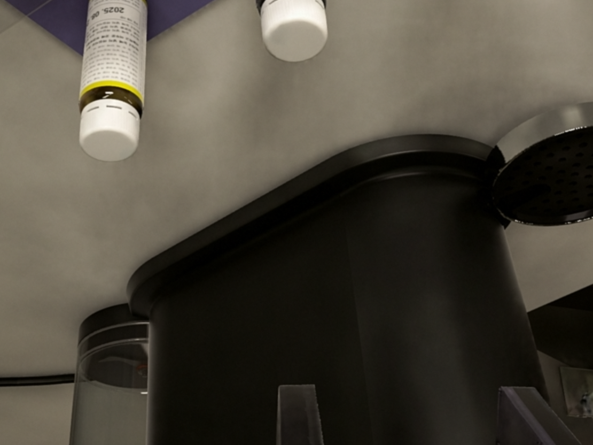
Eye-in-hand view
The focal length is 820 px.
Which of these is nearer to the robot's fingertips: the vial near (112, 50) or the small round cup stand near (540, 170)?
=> The vial
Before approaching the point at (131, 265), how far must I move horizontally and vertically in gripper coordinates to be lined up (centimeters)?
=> Left by 11.5 centimetres, down by 5.7 centimetres
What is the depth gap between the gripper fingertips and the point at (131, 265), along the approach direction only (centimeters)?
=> 35.9 centimetres
